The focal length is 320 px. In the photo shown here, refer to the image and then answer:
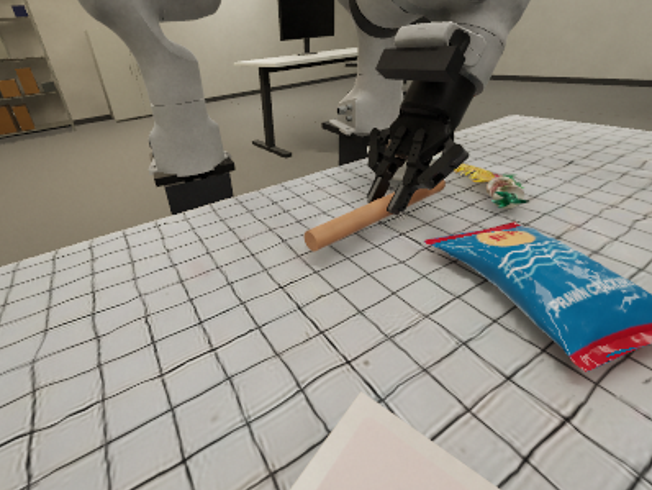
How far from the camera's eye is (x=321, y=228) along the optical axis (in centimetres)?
37.9

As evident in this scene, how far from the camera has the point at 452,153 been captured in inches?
15.23

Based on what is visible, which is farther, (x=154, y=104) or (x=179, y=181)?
(x=179, y=181)

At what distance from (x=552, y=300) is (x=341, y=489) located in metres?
0.252

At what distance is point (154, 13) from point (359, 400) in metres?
0.640

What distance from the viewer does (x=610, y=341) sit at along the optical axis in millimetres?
298

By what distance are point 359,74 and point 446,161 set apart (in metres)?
0.525

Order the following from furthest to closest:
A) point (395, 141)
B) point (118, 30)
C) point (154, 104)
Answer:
point (154, 104) > point (118, 30) > point (395, 141)

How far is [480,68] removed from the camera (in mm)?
381

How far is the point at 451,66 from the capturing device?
339 millimetres

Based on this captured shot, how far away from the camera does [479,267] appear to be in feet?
1.196

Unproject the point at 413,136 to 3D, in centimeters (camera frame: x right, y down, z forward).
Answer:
(10.5, -14.0, 42.1)

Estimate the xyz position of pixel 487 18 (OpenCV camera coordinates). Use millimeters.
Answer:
(172, -252, 369)

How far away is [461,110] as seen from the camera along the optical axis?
40.0cm

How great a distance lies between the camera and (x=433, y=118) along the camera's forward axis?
0.407 metres

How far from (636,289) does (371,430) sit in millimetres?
294

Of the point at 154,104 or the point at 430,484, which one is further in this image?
the point at 154,104

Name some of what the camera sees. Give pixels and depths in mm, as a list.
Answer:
- wooden stick (344,228): 392 mm
